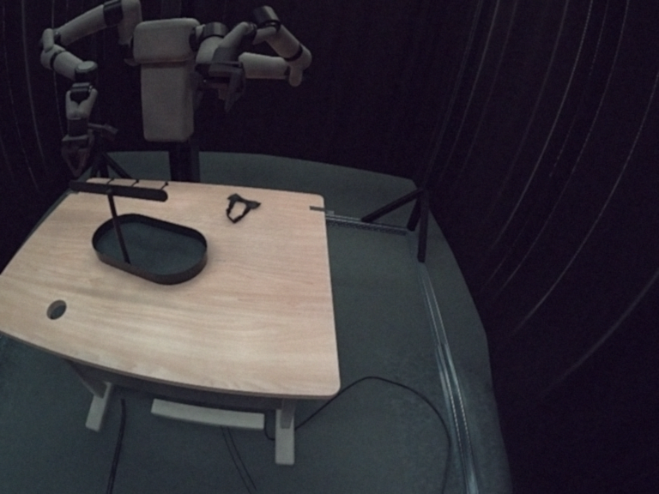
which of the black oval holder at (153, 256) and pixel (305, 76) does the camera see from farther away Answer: Pixel (305, 76) is deeper.
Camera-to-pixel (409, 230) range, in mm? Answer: I'd estimate 1915 mm.
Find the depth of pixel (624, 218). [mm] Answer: 640 mm from the camera.
